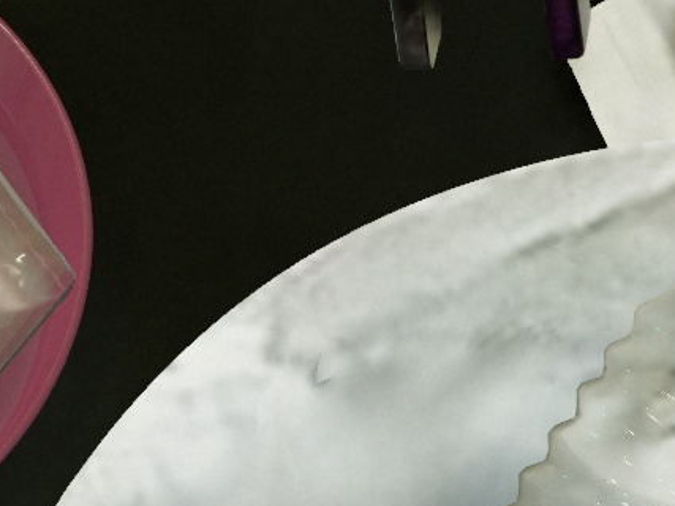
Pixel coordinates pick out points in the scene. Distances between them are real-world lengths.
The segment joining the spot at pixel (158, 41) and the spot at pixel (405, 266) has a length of 0.37 m.
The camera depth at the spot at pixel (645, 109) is 1.57 m.
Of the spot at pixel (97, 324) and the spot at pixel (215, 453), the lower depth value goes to the spot at pixel (215, 453).
